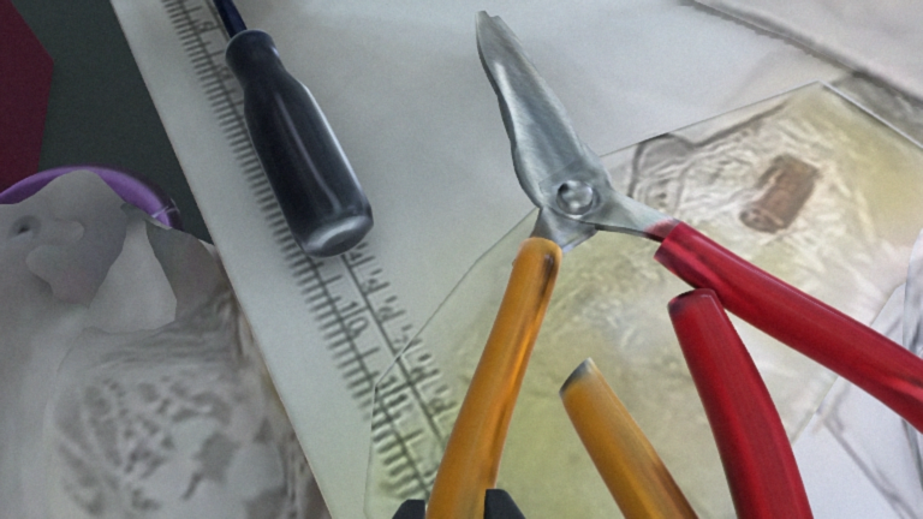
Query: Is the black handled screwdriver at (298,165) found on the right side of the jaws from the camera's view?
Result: No
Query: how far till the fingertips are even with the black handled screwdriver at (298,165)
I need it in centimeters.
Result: 11.3 cm
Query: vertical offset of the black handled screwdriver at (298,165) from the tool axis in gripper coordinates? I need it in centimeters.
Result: Up by 2.5 cm
